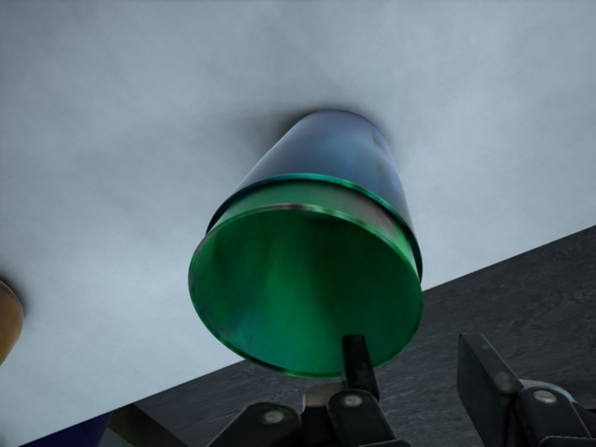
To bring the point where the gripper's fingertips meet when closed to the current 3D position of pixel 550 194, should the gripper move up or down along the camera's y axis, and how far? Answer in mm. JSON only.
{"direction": "up", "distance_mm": 57}

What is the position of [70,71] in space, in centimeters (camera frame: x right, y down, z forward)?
(-10.7, -7.1, 25.3)

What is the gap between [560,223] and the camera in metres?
0.259

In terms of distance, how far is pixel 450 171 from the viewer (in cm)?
25.2

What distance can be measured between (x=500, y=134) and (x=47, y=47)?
20.9 centimetres

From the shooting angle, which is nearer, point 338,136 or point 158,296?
point 338,136

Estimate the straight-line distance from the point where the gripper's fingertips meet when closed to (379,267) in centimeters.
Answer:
5.9

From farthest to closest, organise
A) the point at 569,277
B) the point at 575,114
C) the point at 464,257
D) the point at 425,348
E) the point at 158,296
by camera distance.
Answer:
the point at 425,348
the point at 569,277
the point at 158,296
the point at 464,257
the point at 575,114

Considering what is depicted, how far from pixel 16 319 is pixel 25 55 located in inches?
6.84

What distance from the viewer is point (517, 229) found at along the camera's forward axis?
265mm

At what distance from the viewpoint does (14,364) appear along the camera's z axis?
1.345 ft

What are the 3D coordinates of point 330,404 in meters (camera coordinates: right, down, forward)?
(0.008, 0.042, 0.124)

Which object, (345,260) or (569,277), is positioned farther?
(569,277)

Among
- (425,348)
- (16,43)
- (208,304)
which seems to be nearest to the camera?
(208,304)

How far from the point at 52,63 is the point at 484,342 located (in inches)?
8.77

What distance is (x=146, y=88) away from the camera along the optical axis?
0.824 feet

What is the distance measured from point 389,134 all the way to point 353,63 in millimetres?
37

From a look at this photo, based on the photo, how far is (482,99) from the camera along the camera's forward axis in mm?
229

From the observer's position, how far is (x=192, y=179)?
0.278m

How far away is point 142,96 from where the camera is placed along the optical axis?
254mm

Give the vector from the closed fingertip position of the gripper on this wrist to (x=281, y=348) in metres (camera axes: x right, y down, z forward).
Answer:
(-0.042, 0.005, 0.040)

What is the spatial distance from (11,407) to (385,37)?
1.401 ft

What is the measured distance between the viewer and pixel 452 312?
4.905 ft

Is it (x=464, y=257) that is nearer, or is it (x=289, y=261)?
(x=289, y=261)

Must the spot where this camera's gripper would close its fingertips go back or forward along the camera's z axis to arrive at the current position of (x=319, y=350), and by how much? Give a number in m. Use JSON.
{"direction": "forward", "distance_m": 0.039}

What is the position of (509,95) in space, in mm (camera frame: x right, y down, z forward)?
(89, -54, 226)

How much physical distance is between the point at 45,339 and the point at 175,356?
9.7cm
